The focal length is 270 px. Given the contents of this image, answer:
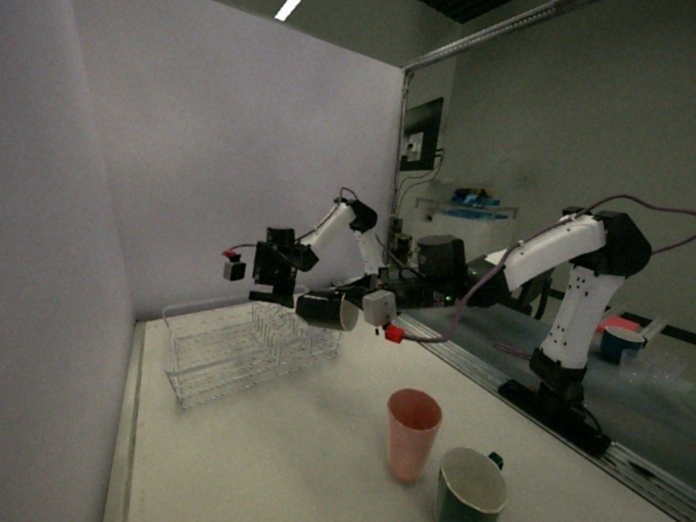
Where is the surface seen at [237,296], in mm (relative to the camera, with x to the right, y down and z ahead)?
(-333, 110, 838)

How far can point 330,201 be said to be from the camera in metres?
1.184

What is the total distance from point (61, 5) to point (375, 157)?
977 mm

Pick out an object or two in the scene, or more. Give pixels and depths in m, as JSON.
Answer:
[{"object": "black cup", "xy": [328, 311], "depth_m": 0.505}, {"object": "dark green cup", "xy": [487, 497], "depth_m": 0.380}, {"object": "pink cup", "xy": [405, 410], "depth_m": 0.484}, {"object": "blue mug", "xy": [638, 342], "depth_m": 0.742}, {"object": "tumbler", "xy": [638, 369], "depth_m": 0.685}, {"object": "white wire dish rack", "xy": [185, 371], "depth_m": 0.512}]

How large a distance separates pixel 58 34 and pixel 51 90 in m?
0.184

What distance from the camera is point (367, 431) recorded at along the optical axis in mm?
537

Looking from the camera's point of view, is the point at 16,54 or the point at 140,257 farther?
the point at 140,257

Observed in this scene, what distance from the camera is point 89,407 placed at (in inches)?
16.60

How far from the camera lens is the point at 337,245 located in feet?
4.145

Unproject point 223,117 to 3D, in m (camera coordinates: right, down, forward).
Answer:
(-0.397, -0.459, 0.895)

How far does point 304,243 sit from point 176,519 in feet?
1.930

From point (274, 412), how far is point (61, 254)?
450 millimetres

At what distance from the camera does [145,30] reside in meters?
0.750

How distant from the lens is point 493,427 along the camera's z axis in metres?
0.561

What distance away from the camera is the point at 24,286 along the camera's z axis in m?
0.295

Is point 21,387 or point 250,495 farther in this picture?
point 250,495

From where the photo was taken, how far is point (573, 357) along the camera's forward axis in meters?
0.515

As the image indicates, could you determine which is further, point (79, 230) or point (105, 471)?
point (79, 230)
